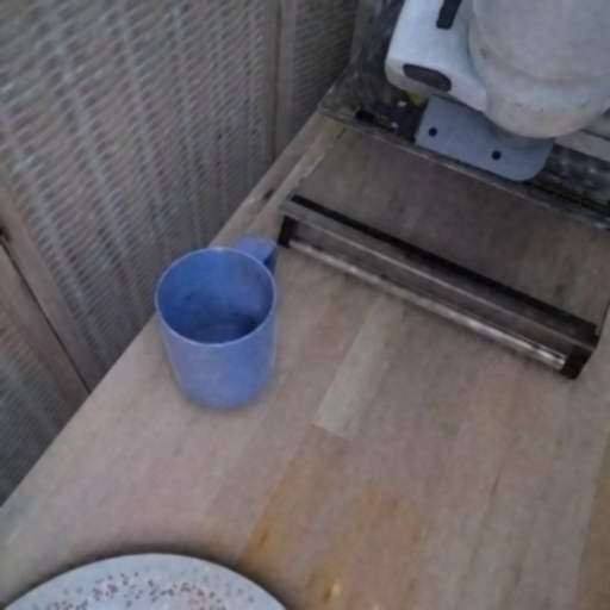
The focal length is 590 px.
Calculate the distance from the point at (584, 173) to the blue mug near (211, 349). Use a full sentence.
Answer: The actual distance between the point at (584, 173) and the blue mug near (211, 349) is close to 32.1 cm.
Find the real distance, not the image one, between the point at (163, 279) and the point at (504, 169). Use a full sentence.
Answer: The point at (163, 279) and the point at (504, 169) are 24.0 cm apart.
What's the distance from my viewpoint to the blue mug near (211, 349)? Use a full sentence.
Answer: The image puts the blue mug near (211, 349) at a depth of 37.9 cm.
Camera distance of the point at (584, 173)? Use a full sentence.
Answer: The camera is separated from the point at (584, 173) by 46.4 cm.
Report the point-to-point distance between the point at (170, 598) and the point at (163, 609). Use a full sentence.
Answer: Between the point at (170, 598) and the point at (163, 609), the distance is 0.7 cm.
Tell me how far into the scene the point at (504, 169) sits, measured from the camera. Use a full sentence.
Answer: The camera is separated from the point at (504, 169) by 39.3 cm.
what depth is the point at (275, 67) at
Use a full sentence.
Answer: The point at (275, 67) lies at roughly 70.3 cm from the camera.
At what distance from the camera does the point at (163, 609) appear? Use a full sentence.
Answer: The camera sees the point at (163, 609) at a depth of 37.1 cm.
